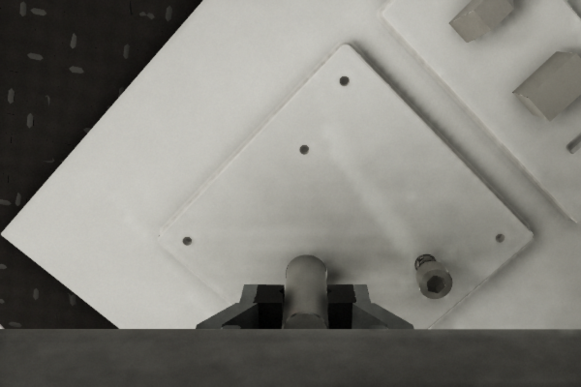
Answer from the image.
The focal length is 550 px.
### how far in front of the tool tip is the angular peg at (x=470, y=21), along the approach
1.2 centimeters.

### Left or right: which way must the jaws travel to line up with the angular peg at (x=470, y=21)?
Right.

### How much do I need to move up or down, in my own frame, to center the gripper on the angular peg at (x=470, y=21)?
10.0 centimeters up.

### Side of the grey rectangular plug at (x=571, y=77) with respect to the end effector: left or right?
Right.

### Up or down, and how much, to bring the fingers in line with the grey rectangular plug at (x=571, y=77) in the wrist camera picture?
8.1 centimeters up.

### Along the approach direction, how far is the grey rectangular plug at (x=571, y=77) past the fingertips?
0.7 centimeters.

